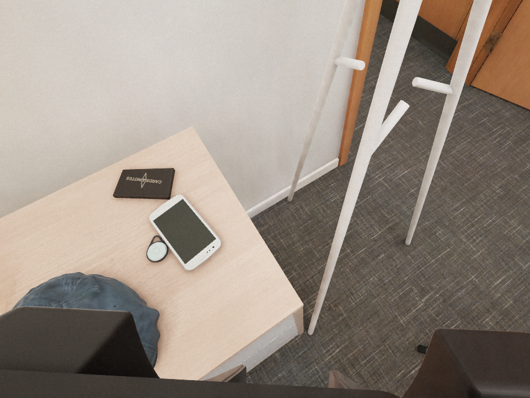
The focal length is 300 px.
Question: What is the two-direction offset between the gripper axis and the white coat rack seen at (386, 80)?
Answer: Slide 89 mm to the right and 131 mm up.

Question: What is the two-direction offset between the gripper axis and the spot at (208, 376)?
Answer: Slide 131 mm to the left and 285 mm down.

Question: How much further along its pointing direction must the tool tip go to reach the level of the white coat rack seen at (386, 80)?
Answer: Roughly 219 mm.

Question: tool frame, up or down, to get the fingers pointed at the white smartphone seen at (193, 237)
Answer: To aim directly at the white smartphone seen at (193, 237), the end effector must shift, in its own frame, down.

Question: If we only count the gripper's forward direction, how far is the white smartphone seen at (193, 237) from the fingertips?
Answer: Around 322 mm forward.

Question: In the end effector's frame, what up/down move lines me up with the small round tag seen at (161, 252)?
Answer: The up/down move of the end effector in its own frame that lines it up with the small round tag seen at (161, 252) is 123 mm down.

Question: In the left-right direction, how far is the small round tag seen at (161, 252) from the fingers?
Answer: For the small round tag seen at (161, 252): 214 mm to the left.

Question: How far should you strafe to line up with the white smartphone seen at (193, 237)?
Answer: Roughly 167 mm to the left for the white smartphone seen at (193, 237).

